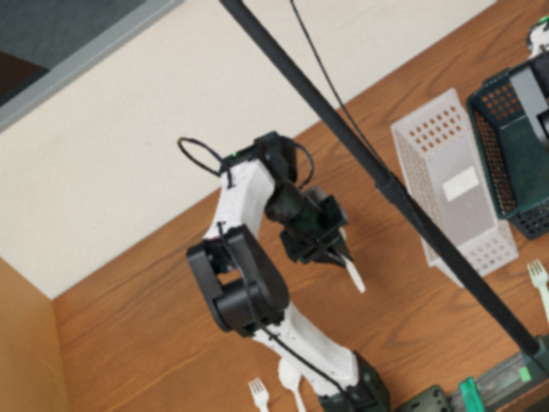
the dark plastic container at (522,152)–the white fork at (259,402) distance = 0.58 metres
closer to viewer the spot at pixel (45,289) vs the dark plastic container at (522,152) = the dark plastic container at (522,152)
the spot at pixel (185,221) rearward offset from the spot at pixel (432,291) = 0.46 metres
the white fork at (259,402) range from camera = 2.90 metres
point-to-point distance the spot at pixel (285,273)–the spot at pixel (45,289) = 0.54 metres
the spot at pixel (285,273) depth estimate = 3.06 metres
